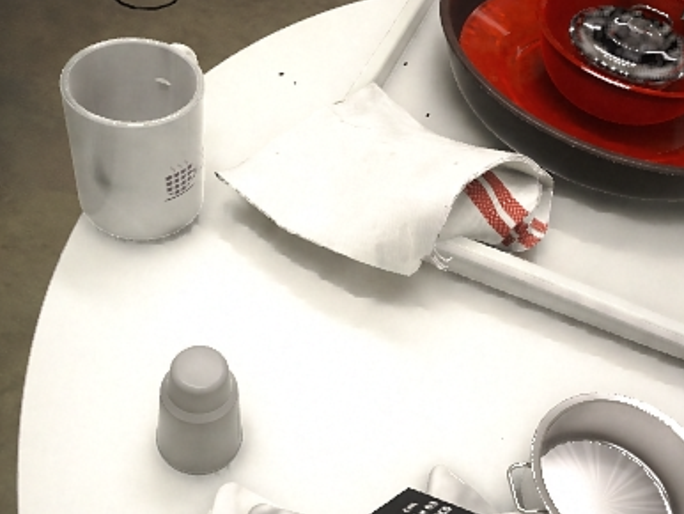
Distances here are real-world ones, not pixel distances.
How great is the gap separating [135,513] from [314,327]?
6.14 inches

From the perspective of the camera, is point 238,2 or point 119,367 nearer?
point 119,367

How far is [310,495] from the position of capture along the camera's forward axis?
0.424m

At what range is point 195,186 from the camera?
517 millimetres

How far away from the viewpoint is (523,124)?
0.576 meters

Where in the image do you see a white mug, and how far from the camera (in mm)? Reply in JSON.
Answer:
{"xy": [108, 100], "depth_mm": 522}

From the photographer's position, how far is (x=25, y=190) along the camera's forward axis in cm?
149.9

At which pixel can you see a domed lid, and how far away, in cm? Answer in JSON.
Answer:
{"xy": [652, 54], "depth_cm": 62.8}

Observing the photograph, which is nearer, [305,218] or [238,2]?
[305,218]

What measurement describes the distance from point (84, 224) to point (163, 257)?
5.9 cm

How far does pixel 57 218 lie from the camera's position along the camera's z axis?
1.464 meters

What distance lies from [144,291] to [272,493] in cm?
15.5

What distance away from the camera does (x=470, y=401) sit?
0.478 m

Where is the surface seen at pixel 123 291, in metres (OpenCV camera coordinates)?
(-0.135, 0.021, 0.495)

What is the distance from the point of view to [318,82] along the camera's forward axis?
2.159ft

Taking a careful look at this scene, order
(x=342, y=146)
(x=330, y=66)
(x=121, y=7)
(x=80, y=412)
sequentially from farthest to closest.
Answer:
(x=121, y=7) → (x=330, y=66) → (x=342, y=146) → (x=80, y=412)

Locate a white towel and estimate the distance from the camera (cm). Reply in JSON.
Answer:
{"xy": [346, 188], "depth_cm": 51.6}

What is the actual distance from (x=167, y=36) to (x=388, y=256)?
5.037ft

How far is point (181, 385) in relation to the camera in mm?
378

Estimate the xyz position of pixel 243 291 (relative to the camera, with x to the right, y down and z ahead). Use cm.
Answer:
(-6.2, 2.2, 50.8)
